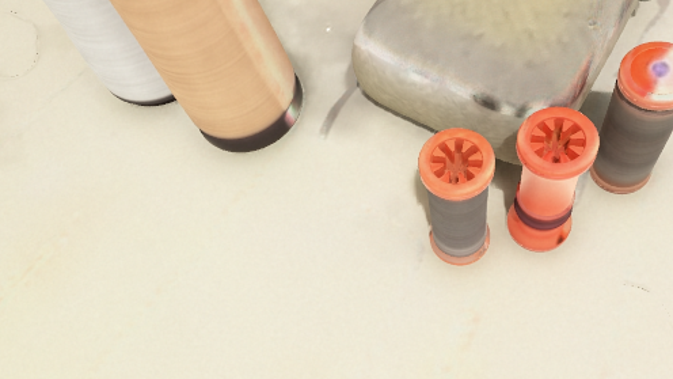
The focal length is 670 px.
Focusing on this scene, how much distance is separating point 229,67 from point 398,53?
5.6 centimetres

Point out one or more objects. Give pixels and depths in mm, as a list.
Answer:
- peach thread cone (189,33): 200 mm
- orange thread spool (562,132): 179 mm
- grey thread spool (643,125): 188 mm

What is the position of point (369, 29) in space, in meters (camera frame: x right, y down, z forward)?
(0.012, -0.056, 0.234)

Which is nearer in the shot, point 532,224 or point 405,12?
point 532,224

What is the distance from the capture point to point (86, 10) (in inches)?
8.95

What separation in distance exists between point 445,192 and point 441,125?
0.204 feet

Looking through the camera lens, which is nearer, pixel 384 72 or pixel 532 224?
pixel 532 224

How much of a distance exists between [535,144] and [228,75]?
101 mm

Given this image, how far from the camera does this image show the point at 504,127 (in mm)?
214

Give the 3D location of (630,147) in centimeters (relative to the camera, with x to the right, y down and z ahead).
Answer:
(8.6, -1.2, 20.0)

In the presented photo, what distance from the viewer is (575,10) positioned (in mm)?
219

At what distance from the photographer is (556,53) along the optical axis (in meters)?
0.214

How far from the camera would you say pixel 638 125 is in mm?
188

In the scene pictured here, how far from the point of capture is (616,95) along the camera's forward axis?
188 millimetres

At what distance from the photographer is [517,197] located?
0.679 ft

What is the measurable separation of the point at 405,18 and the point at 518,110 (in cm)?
5.2

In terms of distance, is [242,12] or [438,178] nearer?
[438,178]

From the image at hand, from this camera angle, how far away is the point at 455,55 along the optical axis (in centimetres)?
22.1
